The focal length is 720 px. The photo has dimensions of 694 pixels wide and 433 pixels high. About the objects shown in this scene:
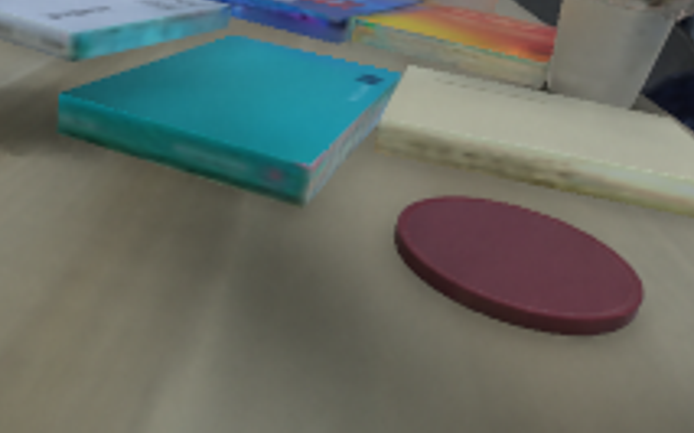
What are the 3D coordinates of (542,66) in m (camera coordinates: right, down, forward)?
(0.155, -0.122, 0.584)

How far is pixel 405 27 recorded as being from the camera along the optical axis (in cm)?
62.3

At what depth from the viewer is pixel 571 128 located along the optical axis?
0.419m

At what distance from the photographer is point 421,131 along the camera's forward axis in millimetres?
371

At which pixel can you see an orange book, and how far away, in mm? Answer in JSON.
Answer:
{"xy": [532, 63], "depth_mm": 586}

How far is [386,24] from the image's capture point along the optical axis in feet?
2.036

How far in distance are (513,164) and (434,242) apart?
0.114 metres

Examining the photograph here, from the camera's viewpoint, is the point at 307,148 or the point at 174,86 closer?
the point at 307,148

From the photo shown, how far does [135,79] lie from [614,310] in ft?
0.778

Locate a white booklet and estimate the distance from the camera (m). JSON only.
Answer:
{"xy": [112, 14], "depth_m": 0.474}

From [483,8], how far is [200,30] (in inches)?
15.65

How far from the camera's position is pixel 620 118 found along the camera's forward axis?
1.513 feet

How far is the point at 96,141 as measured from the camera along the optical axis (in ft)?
1.027

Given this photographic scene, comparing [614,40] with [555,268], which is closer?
[555,268]

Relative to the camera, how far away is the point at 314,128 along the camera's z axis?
13.08 inches

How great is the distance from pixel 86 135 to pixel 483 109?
227mm

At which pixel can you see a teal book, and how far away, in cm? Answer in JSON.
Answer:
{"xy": [307, 122], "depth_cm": 33.9}

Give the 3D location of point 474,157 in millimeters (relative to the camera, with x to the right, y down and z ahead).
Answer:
(64, -31, 375)

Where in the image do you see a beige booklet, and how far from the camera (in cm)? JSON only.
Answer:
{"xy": [490, 138], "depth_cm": 37.2}

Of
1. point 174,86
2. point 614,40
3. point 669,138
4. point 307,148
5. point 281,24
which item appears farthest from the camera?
point 281,24

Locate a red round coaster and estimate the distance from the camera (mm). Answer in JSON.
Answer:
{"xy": [549, 275], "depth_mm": 275}

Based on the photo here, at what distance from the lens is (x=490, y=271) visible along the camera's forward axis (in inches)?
10.54
